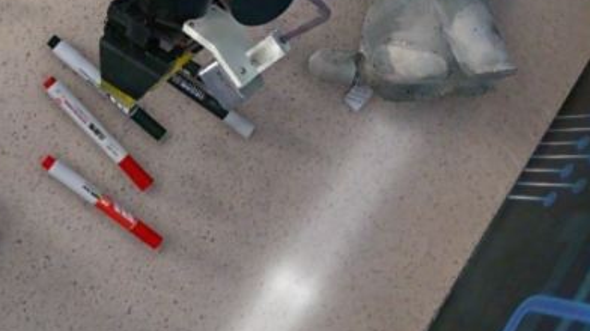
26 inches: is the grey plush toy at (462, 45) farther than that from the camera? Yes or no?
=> Yes.
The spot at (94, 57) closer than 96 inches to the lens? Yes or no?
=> Yes.
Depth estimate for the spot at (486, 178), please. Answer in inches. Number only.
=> 50.7
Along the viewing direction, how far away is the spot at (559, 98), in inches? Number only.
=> 51.9
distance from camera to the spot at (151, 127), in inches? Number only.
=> 45.3
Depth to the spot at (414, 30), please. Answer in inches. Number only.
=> 46.2
